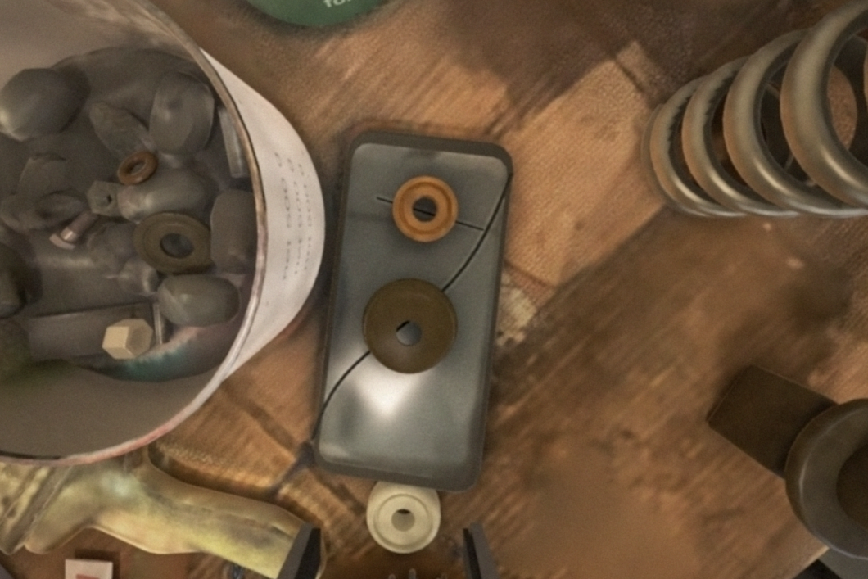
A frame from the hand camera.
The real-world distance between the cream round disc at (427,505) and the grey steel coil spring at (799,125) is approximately two hundred one millimetres.
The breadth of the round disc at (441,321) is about forty-two millimetres.
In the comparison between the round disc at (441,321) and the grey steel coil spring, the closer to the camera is the grey steel coil spring.
